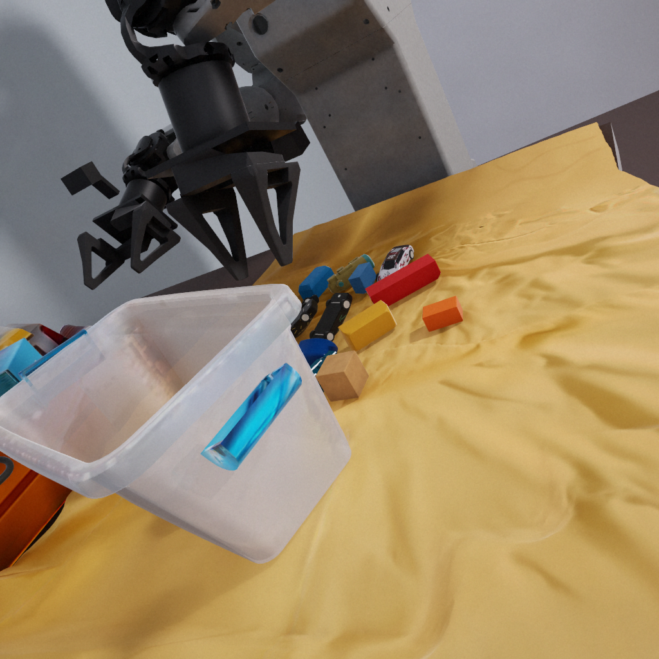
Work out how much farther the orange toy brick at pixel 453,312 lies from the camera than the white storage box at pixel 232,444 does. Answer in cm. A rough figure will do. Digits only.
21
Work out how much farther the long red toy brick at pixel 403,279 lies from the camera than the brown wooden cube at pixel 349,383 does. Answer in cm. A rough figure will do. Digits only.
11
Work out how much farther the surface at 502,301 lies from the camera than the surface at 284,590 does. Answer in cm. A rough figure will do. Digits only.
15
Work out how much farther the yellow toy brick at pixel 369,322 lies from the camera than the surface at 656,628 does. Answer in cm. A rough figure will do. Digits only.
33
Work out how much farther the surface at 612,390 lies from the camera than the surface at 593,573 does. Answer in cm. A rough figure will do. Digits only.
12
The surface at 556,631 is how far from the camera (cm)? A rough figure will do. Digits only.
24
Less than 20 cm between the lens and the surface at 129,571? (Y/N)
N
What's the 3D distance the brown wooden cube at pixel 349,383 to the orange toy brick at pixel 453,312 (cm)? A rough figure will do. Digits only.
11
